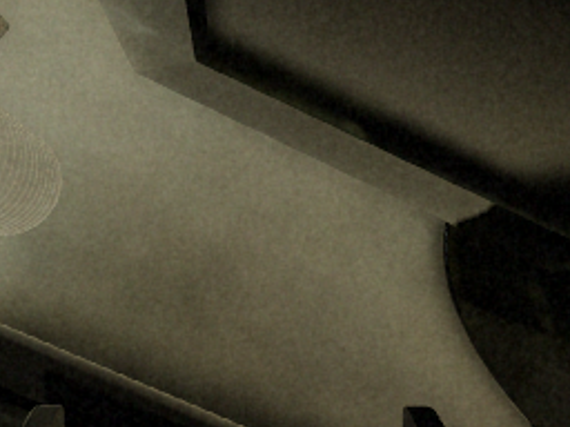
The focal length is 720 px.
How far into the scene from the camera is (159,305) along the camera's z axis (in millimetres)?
398

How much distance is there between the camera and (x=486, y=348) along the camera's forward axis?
0.402m

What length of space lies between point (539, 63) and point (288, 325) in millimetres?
258

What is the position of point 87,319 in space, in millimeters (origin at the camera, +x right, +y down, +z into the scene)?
(-109, 58, 394)

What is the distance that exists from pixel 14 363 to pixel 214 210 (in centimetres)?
13.7

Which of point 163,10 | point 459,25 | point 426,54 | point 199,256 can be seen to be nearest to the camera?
point 459,25

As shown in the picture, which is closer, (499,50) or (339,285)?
(499,50)

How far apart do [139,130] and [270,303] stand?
124mm

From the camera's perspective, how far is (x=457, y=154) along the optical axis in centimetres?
27.6

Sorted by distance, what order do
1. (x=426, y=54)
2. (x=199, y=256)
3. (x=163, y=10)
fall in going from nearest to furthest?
(x=426, y=54)
(x=163, y=10)
(x=199, y=256)

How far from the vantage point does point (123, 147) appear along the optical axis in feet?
1.325

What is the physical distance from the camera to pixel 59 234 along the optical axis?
0.396 metres

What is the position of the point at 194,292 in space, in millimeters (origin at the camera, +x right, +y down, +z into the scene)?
(-51, 44, 400)

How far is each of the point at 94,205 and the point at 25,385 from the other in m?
0.116

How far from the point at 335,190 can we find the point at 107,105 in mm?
140

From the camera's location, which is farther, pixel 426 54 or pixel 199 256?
pixel 199 256

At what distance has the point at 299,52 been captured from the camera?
24.1 cm

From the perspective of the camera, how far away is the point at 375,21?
0.189 meters

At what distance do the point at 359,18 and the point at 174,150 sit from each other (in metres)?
0.231

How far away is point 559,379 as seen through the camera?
40.3cm

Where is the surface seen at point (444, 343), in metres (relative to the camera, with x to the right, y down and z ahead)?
(0.087, 0.071, 0.410)

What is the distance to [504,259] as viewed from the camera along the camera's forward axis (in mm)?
407

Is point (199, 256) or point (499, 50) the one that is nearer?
point (499, 50)
